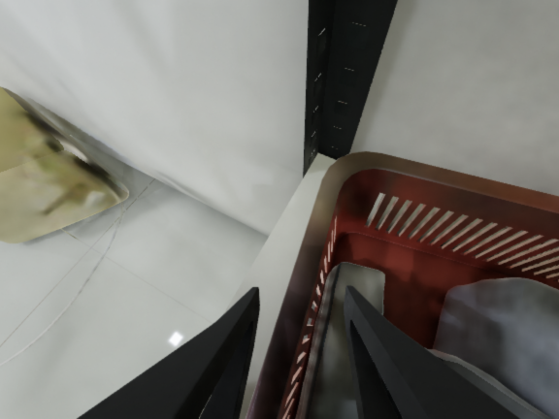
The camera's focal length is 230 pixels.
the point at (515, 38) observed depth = 4.4 in
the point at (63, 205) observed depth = 32.2 in
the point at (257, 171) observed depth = 16.7 in
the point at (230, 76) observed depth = 10.1 in
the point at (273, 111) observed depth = 10.5 in
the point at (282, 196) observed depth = 18.1 in
